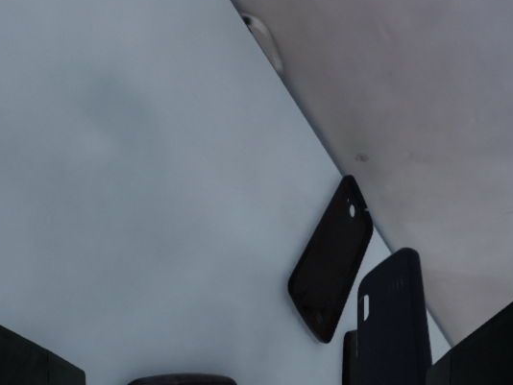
For this frame, decide whether the end effector is aligned with the black back cover at column 320, row 273 to within 20 millimetres.
no
if the hand moves 500 millimetres straight ahead, does it still fall short of the black back cover at column 320, row 273
no
How far do the arm's fingertips sit from the point at column 359, row 292?
140 millimetres
